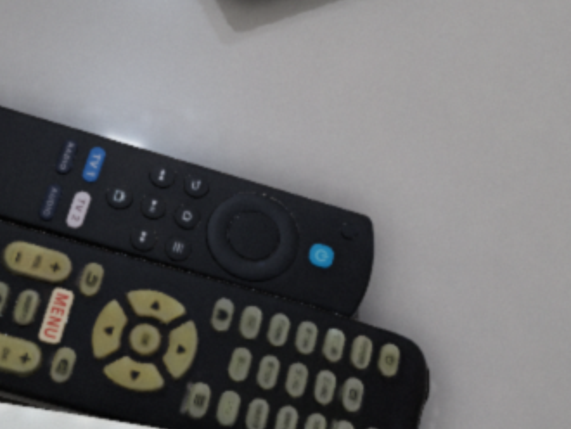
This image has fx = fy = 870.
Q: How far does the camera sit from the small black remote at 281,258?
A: 10.9 inches.
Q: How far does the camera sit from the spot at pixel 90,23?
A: 12.5 inches.
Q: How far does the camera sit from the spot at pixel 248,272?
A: 10.7 inches.
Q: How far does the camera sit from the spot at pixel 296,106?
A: 12.7 inches.
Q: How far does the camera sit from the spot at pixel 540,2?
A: 14.4 inches.
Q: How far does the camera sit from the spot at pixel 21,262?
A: 10.0 inches.
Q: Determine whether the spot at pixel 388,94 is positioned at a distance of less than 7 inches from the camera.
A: No.
